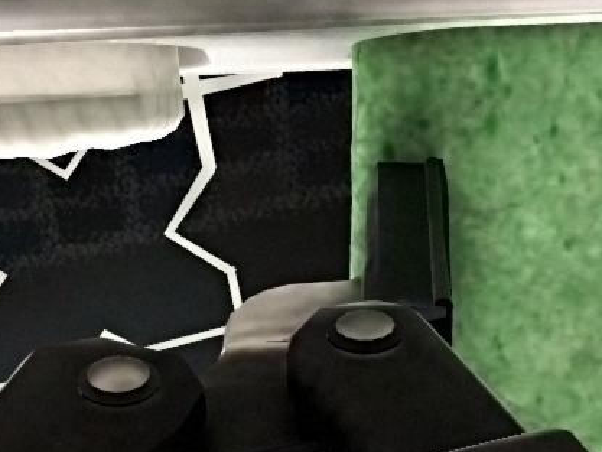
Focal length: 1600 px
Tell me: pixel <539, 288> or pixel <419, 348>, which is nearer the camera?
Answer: pixel <419, 348>
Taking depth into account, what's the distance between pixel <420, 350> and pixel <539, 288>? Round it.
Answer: 4 centimetres
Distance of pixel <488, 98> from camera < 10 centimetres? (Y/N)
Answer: N
